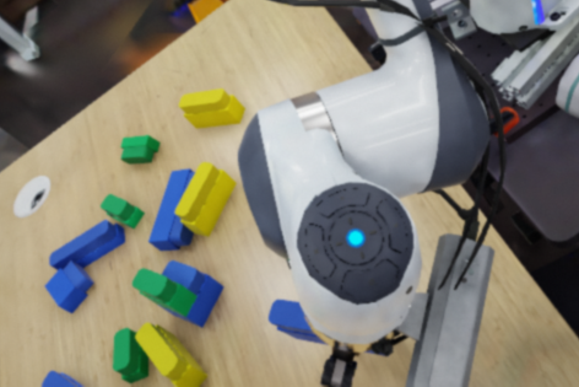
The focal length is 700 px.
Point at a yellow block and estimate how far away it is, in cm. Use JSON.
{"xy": [196, 205], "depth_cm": 101.7}
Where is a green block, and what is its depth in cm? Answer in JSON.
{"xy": [145, 146], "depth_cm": 120.3}
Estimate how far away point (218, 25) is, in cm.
134.5
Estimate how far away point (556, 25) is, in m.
0.90
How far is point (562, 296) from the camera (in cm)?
133.1
